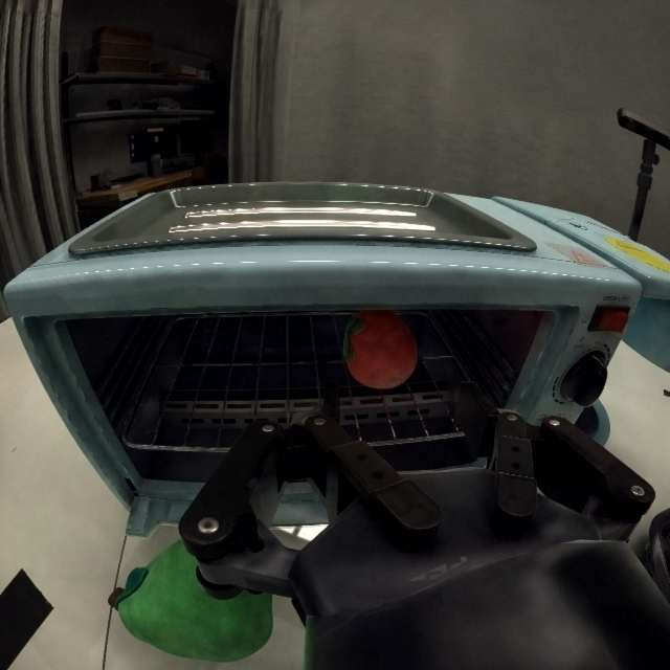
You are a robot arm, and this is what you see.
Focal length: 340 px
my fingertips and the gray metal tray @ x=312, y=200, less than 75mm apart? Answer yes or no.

No

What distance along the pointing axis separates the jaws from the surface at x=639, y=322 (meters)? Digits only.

0.027

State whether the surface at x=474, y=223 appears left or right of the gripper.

right

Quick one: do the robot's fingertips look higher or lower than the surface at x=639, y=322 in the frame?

Lower

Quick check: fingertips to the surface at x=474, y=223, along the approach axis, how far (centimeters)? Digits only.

4.4

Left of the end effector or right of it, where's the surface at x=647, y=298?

right

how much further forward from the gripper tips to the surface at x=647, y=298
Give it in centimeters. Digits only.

2.2

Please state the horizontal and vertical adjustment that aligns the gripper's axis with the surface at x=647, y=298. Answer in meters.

0.196 to the right; 0.054 up

